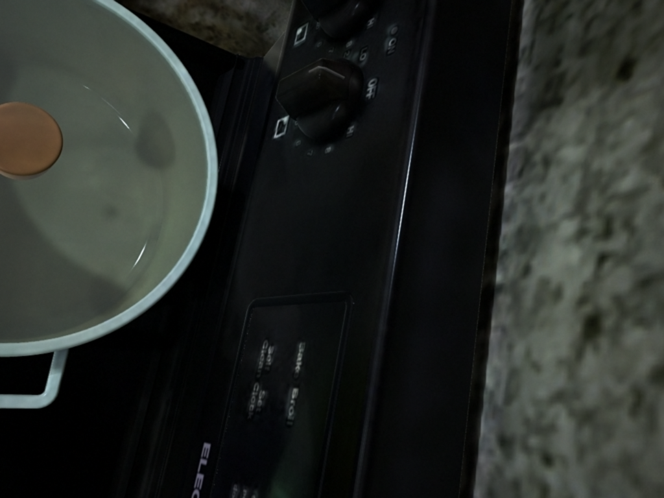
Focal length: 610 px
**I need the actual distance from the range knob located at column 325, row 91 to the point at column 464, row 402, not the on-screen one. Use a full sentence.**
From the range knob located at column 325, row 91 to the point at column 464, row 402 it is 0.182 m.

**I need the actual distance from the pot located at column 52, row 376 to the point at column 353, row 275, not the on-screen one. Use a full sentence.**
From the pot located at column 52, row 376 to the point at column 353, row 275 it is 0.201 m.

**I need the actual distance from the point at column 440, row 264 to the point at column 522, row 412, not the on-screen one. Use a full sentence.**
From the point at column 440, row 264 to the point at column 522, row 412 it is 0.085 m.

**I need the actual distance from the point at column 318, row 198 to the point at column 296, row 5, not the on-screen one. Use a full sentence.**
From the point at column 318, row 198 to the point at column 296, row 5 it is 0.182 m.

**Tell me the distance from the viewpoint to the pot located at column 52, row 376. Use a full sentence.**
The image puts the pot located at column 52, row 376 at a depth of 0.369 m.

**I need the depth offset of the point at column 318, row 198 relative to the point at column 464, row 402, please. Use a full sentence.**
The depth of the point at column 318, row 198 exceeds that of the point at column 464, row 402 by 0.052 m.

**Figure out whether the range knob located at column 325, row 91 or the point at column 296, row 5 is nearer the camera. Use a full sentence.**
Between the point at column 296, row 5 and the range knob located at column 325, row 91, the one that comes first in depth is the range knob located at column 325, row 91.

